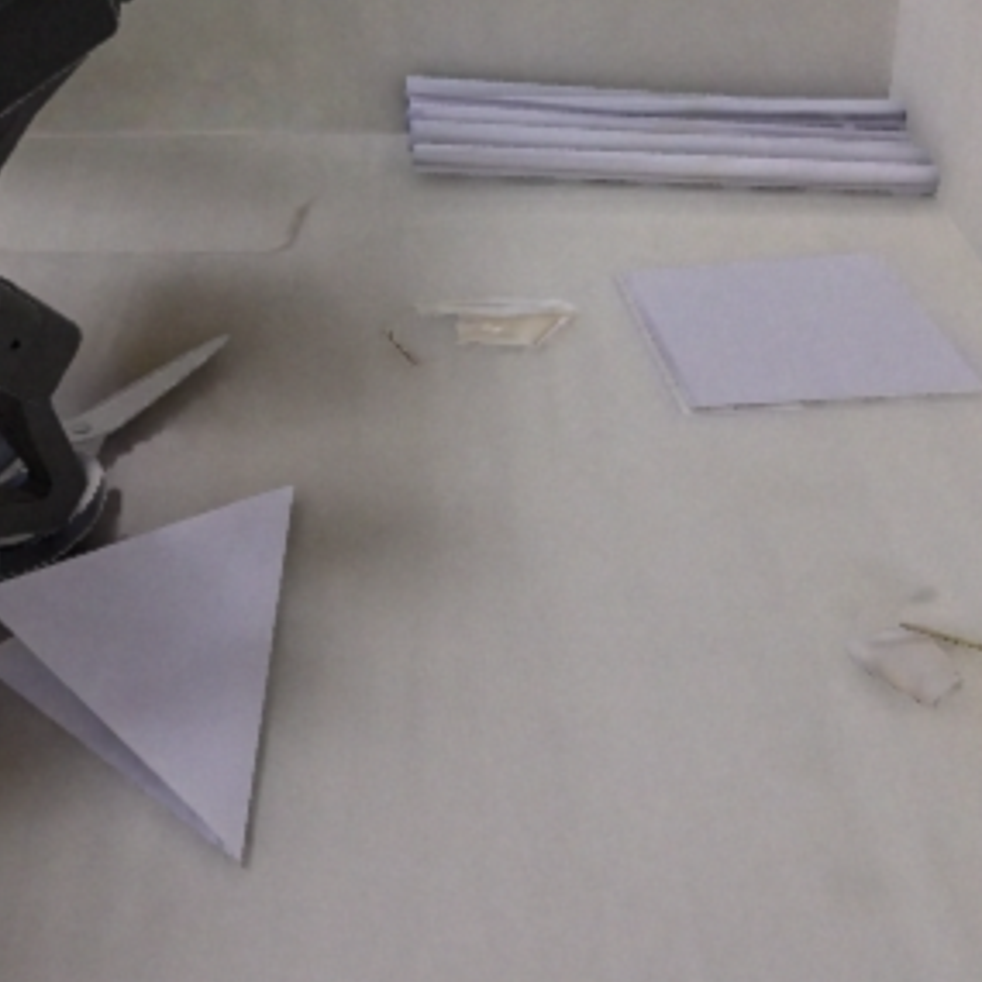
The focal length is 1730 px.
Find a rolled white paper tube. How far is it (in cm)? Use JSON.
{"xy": [894, 115], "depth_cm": 72.3}
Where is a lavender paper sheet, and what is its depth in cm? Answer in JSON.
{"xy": [776, 325], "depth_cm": 58.0}
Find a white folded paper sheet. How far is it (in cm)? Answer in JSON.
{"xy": [187, 704], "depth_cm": 39.1}
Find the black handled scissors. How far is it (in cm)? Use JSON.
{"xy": [136, 397], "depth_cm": 51.4}
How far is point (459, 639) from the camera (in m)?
0.427
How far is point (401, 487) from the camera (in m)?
0.488
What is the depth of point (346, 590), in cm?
44.4
